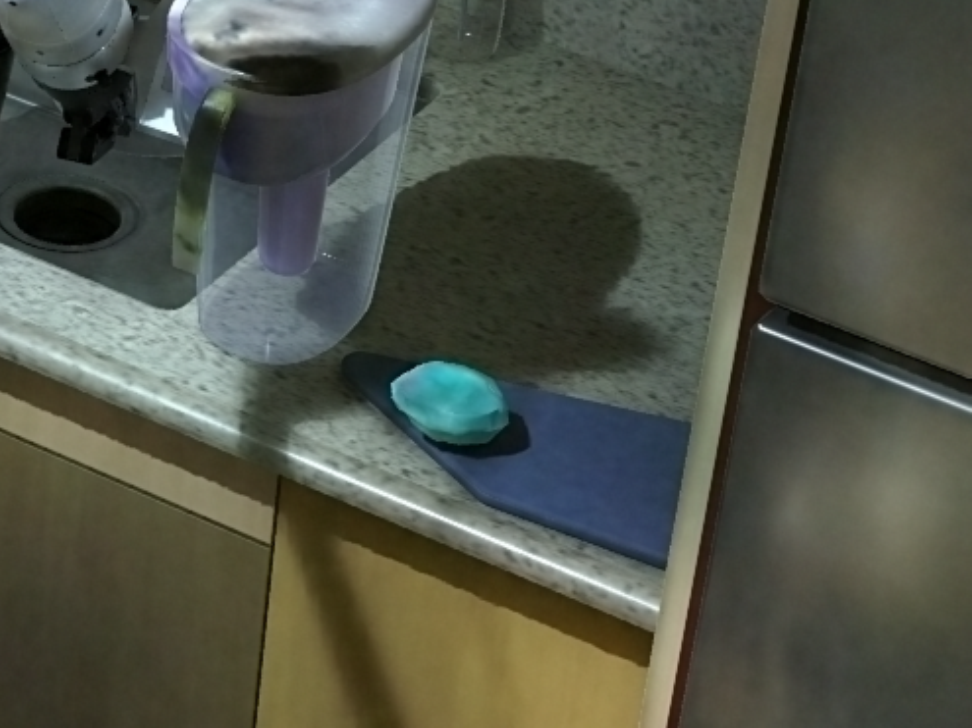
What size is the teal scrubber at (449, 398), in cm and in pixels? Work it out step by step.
Physical span ≈ 6.8 cm
Opposite edges: (418, 367), (490, 439)
Span in pixels = sqrt((490 - 418)^2 + (439 - 367)^2) = 102 px
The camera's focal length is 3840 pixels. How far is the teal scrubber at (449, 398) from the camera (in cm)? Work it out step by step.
Depth = focal length * physical span / span in pixels = 3840 * 6.8 / 102 = 256.0 cm
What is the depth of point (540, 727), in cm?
258.4
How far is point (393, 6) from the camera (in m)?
2.53
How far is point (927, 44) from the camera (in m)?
2.01
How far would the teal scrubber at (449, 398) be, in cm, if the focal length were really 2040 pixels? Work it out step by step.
Depth = focal length * physical span / span in pixels = 2040 * 6.8 / 102 = 136.0 cm
